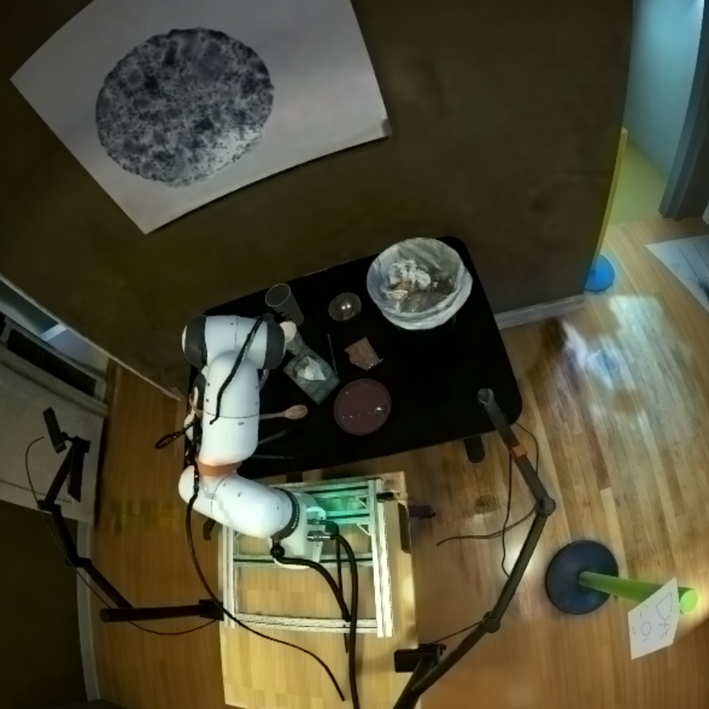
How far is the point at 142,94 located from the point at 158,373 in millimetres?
1659

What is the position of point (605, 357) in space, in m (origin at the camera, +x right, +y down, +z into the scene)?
(1.318, 0.002, 1.728)

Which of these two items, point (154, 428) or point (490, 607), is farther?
point (154, 428)

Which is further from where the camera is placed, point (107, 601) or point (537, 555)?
point (107, 601)

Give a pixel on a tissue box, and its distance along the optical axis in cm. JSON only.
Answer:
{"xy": [316, 386], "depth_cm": 119.3}

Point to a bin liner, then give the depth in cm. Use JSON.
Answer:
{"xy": [443, 267], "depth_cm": 112.4}

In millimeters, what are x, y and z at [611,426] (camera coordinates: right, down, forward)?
(1253, 337, 1564)

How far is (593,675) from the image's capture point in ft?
3.395

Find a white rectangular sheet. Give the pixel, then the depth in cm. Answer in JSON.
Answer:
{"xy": [650, 628], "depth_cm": 53.6}

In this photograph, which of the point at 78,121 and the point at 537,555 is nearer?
the point at 78,121

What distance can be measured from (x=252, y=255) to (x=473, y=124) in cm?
93.4

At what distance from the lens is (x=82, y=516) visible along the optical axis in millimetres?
2119

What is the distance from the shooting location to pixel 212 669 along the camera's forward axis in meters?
1.511

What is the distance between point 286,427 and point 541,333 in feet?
4.728

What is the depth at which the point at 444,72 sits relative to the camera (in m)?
0.881

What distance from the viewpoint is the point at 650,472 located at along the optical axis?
1.394m

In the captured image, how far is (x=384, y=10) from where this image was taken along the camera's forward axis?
0.714 m

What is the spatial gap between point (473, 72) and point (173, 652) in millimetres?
3010

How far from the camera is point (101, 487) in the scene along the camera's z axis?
2.313m

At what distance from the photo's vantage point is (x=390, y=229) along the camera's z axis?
1.412m
